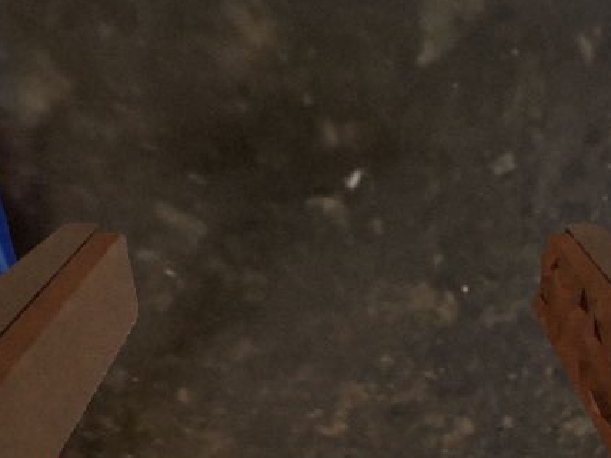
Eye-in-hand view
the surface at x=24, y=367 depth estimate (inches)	1.9
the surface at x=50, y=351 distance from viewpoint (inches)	2.0
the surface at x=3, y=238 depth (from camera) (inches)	5.3
